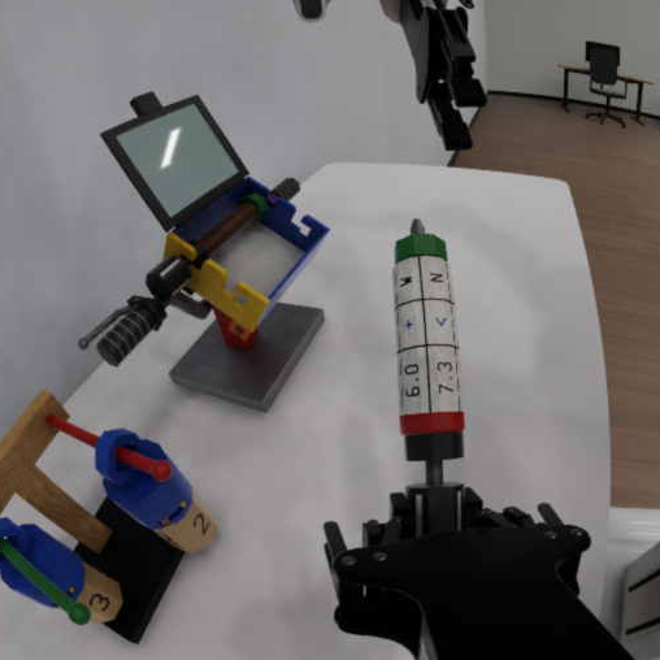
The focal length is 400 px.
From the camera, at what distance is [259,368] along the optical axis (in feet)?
1.366

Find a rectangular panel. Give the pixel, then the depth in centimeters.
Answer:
(156, 161), 29.2 centimeters

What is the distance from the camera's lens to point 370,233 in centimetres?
65.1

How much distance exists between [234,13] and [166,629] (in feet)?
2.935

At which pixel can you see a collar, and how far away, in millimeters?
[403, 252], 196 millimeters

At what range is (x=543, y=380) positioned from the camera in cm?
37.0

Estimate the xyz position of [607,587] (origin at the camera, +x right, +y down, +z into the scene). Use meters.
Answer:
(0.467, 0.441, 0.466)

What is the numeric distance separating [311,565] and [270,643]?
0.070 meters

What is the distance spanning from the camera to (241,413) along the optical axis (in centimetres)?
39.6

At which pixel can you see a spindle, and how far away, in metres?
[437,496], 0.158 metres

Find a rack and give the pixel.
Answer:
[14, 465]

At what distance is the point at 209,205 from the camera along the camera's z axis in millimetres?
333

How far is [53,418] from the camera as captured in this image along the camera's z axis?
227 millimetres

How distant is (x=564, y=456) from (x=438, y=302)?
233 mm

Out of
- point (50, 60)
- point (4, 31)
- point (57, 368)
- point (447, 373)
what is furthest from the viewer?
point (57, 368)

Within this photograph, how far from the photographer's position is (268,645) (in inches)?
8.77

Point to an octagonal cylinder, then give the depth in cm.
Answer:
(425, 281), 18.4 cm

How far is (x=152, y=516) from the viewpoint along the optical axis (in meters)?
0.219

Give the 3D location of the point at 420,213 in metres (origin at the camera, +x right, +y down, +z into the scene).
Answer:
(0.162, -0.209, 0.688)

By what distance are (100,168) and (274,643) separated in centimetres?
56.1

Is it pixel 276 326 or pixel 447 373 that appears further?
pixel 276 326

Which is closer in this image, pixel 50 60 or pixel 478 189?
pixel 50 60
